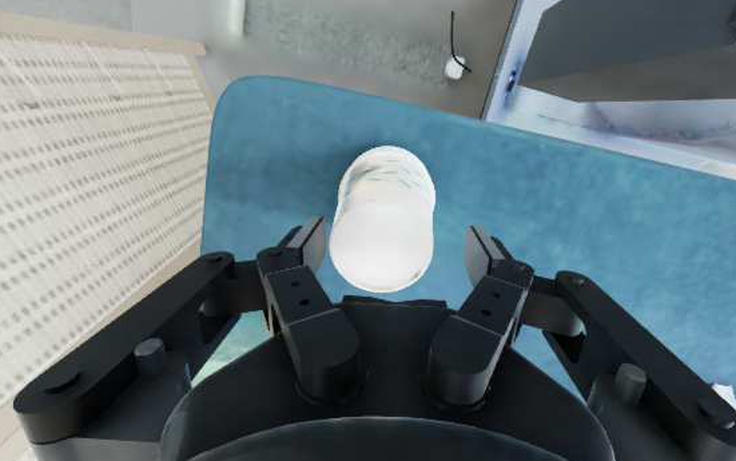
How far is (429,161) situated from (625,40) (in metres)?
0.293

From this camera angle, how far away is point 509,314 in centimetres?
7.5

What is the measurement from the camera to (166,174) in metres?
0.703

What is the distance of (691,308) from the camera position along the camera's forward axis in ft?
0.885

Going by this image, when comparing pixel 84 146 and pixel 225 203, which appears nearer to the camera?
pixel 225 203

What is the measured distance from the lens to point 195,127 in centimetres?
82.3

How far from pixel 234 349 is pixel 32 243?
41.6cm

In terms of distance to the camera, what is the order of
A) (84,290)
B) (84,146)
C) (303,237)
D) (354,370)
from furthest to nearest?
(84,146) → (84,290) → (303,237) → (354,370)

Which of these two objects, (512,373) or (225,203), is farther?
(225,203)

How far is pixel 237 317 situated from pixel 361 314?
0.182 ft

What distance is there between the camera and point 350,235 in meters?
0.155

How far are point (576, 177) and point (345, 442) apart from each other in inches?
11.01

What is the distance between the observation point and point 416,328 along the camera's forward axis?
0.261ft

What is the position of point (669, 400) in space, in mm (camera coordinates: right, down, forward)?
(62, 34, 58)

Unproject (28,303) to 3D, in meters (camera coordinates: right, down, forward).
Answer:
(-0.434, 0.089, 0.454)

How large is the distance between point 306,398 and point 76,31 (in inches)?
32.80

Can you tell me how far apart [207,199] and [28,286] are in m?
0.367

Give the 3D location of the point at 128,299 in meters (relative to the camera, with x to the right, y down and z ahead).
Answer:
(-0.395, 0.110, 0.571)

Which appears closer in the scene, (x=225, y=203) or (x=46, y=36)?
(x=225, y=203)

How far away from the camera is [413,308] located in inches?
3.43

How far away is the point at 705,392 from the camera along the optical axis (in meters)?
0.059

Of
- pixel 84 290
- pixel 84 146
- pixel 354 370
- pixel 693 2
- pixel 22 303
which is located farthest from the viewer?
pixel 84 146

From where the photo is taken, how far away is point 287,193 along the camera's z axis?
266 millimetres
